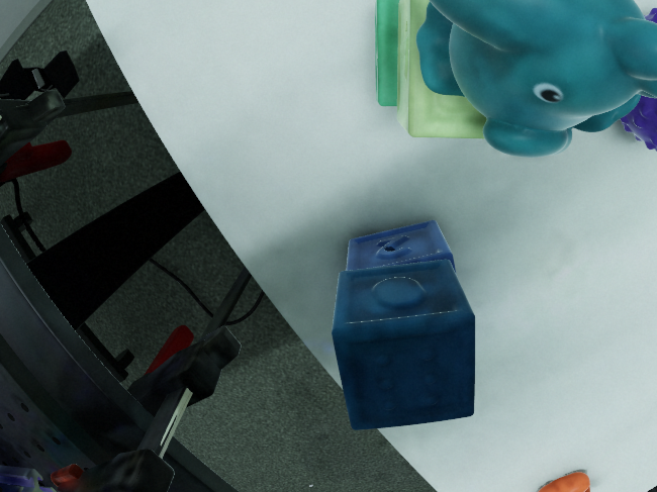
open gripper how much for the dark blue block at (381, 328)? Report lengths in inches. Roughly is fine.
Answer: Maybe 2 inches.
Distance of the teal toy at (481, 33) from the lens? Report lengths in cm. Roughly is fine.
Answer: Maybe 7 centimeters.
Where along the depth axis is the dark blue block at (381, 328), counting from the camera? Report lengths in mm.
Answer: The depth is 150 millimeters.
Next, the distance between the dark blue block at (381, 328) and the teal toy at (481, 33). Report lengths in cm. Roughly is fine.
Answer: Somewhere around 11 centimeters.
